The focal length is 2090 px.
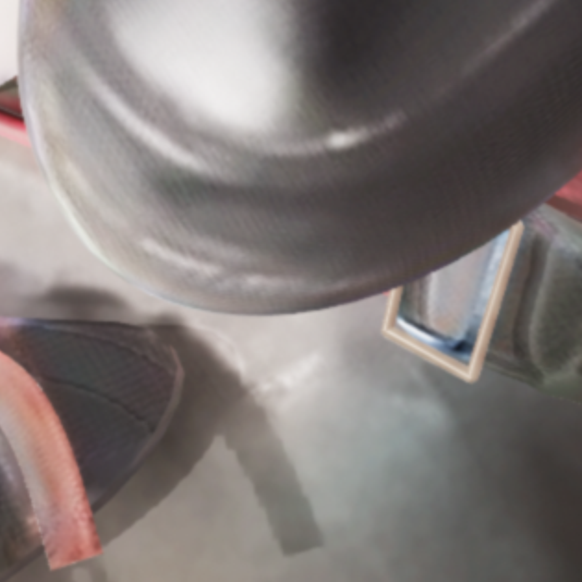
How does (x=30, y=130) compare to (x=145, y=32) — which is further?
(x=30, y=130)

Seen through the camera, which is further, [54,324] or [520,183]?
[54,324]

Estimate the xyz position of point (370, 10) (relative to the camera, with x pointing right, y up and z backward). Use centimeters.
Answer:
(1.2, 4.2, -31.4)

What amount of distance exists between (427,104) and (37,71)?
0.211 feet

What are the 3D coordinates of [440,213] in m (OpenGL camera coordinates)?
(0.023, 0.012, -0.327)

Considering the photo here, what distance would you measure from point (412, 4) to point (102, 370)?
10.67 inches

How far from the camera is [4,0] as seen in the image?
51.8 cm

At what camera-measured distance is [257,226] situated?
0.323 m

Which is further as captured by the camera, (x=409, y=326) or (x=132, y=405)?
(x=132, y=405)

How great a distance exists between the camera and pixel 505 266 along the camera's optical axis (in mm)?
486

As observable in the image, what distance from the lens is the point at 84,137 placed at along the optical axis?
33.1cm

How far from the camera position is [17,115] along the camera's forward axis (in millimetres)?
546

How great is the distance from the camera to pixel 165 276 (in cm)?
33.9

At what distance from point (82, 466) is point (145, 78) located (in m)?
0.257

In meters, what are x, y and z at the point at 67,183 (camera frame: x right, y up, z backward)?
(-0.036, 0.017, -0.339)

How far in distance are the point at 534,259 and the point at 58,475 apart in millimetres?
129

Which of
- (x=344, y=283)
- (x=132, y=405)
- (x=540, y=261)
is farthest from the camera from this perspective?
(x=132, y=405)

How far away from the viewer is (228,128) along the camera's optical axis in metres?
0.319

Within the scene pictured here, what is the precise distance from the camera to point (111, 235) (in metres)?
0.337

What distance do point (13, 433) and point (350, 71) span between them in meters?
0.231

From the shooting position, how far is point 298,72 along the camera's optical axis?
0.316m

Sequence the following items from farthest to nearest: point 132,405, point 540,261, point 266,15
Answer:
point 132,405 → point 540,261 → point 266,15
